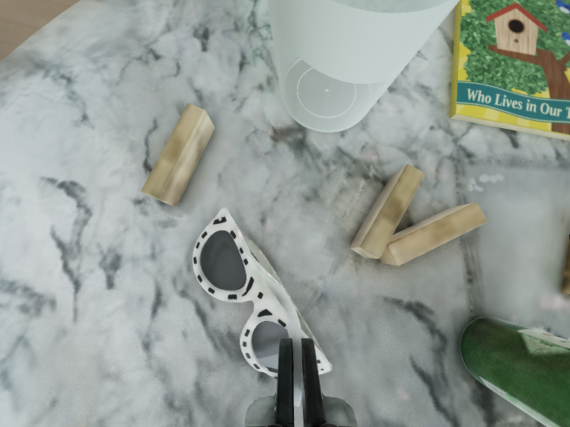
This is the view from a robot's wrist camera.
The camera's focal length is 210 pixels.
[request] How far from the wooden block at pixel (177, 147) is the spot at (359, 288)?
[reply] 17.5 centimeters
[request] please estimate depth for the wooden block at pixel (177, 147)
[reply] 15.9 centimeters
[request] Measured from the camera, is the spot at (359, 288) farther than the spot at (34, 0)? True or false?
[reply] false
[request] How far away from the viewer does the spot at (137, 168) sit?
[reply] 18.2 centimeters
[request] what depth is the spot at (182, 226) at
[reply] 17.5 centimeters
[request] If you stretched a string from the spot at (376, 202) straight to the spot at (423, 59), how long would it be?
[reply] 15.0 centimeters
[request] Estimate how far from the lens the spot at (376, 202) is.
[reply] 17.6 centimeters
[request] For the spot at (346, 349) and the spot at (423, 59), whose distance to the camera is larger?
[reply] the spot at (423, 59)
